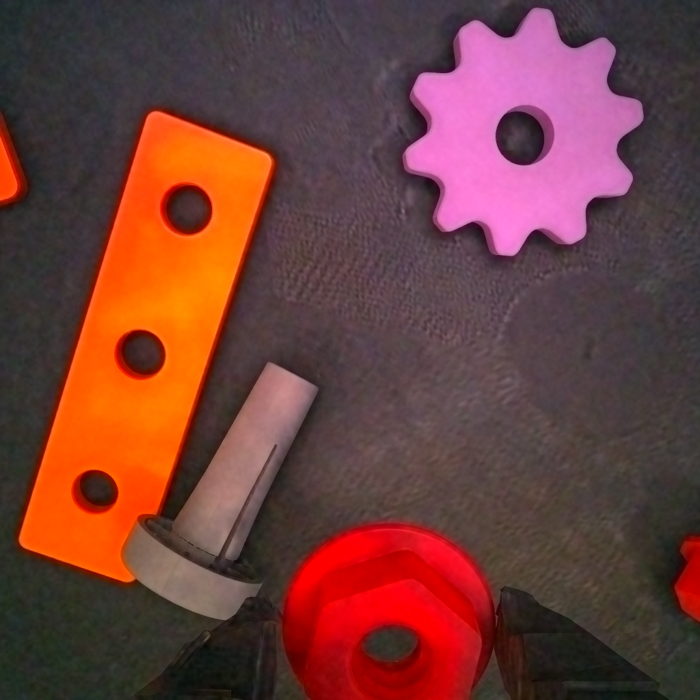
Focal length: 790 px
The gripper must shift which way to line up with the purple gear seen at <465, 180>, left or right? Right
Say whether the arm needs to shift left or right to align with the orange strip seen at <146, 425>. Left
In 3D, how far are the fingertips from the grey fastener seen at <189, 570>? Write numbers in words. Two inches
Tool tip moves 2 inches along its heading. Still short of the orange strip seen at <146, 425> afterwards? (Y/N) Y
